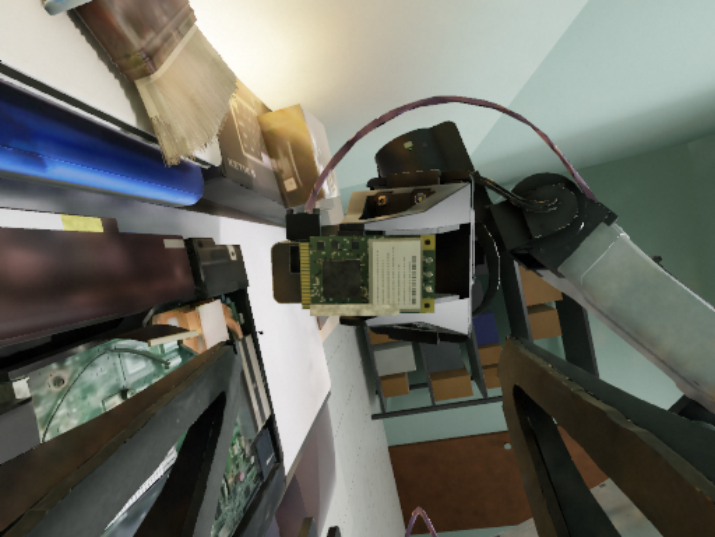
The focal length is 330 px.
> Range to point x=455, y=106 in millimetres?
798
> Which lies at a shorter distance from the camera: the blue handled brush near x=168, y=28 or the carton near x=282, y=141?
blue handled brush
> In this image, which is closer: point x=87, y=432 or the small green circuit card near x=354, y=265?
point x=87, y=432
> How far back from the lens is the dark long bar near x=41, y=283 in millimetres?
135
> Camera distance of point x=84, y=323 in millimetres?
154
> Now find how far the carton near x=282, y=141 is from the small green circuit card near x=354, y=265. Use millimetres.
320
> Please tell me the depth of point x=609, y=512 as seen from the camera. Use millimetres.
259
